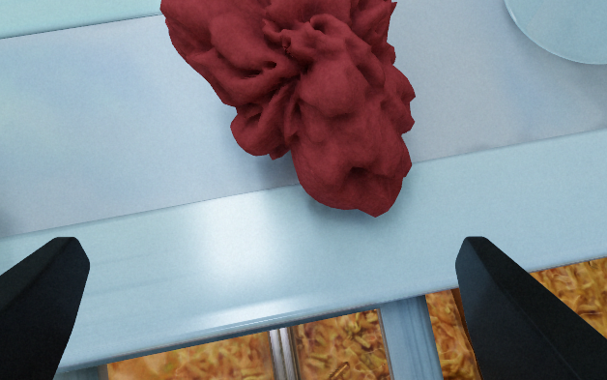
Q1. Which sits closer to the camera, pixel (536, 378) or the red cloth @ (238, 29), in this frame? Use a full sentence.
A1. Between pixel (536, 378) and the red cloth @ (238, 29), the one closer to the camera is pixel (536, 378).

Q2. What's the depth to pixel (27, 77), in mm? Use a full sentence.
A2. From where the picture was taken, pixel (27, 77) is about 238 mm away.

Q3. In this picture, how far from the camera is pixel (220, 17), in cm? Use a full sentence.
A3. Along the camera's viewing axis, pixel (220, 17) is 15.1 cm out.

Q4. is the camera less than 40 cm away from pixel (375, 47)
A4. Yep.

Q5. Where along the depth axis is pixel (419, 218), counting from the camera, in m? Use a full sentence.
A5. Along the camera's viewing axis, pixel (419, 218) is 0.214 m out.

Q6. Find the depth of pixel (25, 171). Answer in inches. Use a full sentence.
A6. Pixel (25, 171) appears at a camera distance of 8.7 in.

